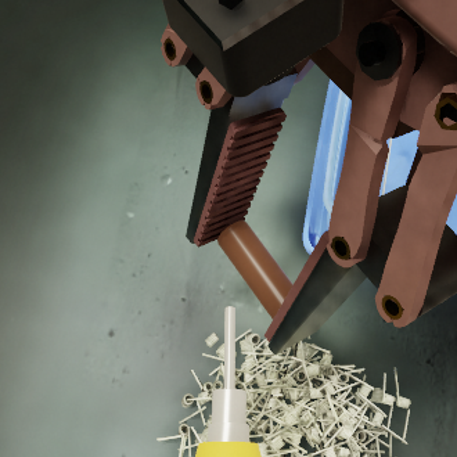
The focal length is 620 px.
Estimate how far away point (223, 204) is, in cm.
20.3
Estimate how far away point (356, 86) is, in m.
0.12
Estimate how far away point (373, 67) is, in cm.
11.7
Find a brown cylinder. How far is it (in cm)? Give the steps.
Pixel: (251, 265)
Opposite edges: (242, 278), (272, 256)
Size in pixels = sqrt((272 - 242)^2 + (278 - 256)^2) = 37 px
Physical size: about 1.3 cm
Depth = focal length * physical size / size in pixels = 620 * 1.3 / 37 = 21.8 cm
